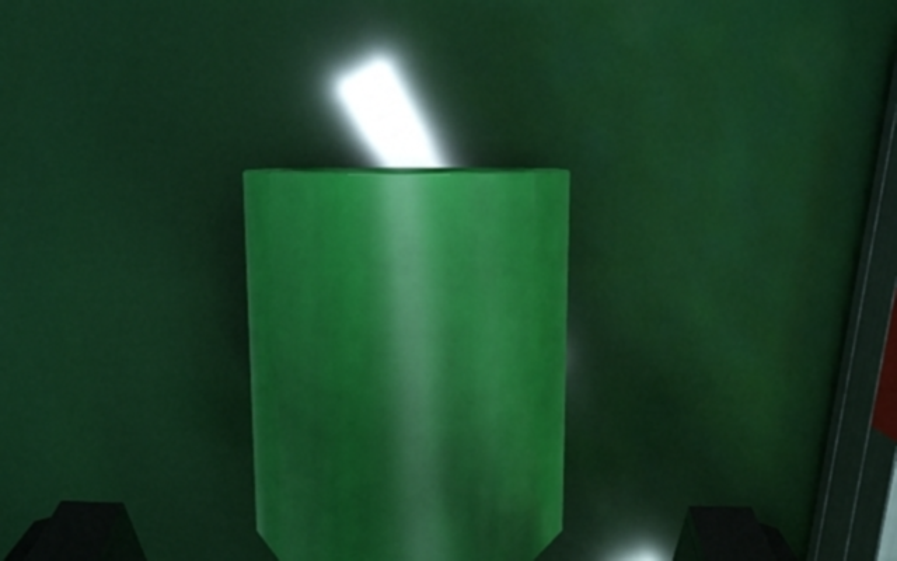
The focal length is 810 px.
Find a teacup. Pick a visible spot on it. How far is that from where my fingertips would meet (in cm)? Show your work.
Where the fingertips would meet: pixel (411, 495), depth ≈ 10.2 cm
Teacup: pixel (363, 300), depth ≈ 10.0 cm
Forward = object depth − fingertip depth = 10.0 − 10.2 = -0.2 cm
Right of the fingertips ≈ -0.6 cm
Down from the fingertips ≈ -2.4 cm
Total distance = √(forward² + right² + down²) = √((-0.2)² + (-0.6)² + (-2.4)²) = 2.5 cm
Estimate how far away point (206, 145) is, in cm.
14.4
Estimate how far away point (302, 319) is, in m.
0.105
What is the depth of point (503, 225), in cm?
10.3
